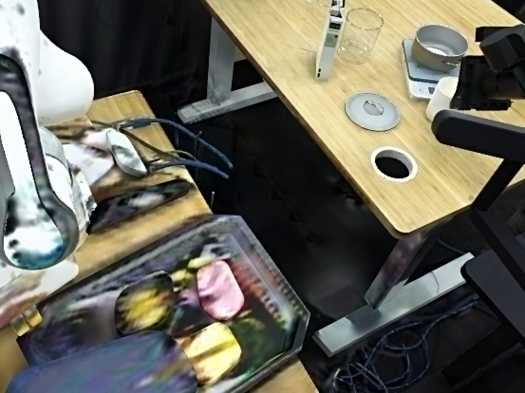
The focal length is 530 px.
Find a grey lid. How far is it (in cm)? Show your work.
Location: (375, 104)
Edge pixels: (345, 102), (399, 120)
Apparent size = √((399 − 345)² + (120 − 102)²) = 57 px
Actual size ≈ 12.1 cm
Distance = focal length × actual size ÷ apparent size = 530 × 12.1 ÷ 57 = 112.5 cm
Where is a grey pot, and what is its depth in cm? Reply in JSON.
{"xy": [438, 39], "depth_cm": 126.7}
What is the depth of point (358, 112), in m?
1.137
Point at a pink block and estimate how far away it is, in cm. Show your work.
Location: (215, 302)
Edge pixels: (204, 265), (231, 319)
Apparent size = √((231 − 204)² + (319 − 265)²) = 60 px
Actual size ≈ 10.8 cm
Distance = focal length × actual size ÷ apparent size = 530 × 10.8 ÷ 60 = 95.4 cm
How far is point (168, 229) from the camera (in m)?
1.006
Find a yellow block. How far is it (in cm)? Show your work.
Location: (208, 363)
Edge pixels: (200, 330), (223, 376)
Apparent size = √((223 − 200)² + (376 − 330)²) = 51 px
Actual size ≈ 8.0 cm
Distance = focal length × actual size ÷ apparent size = 530 × 8.0 ÷ 51 = 83.1 cm
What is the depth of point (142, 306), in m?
0.867
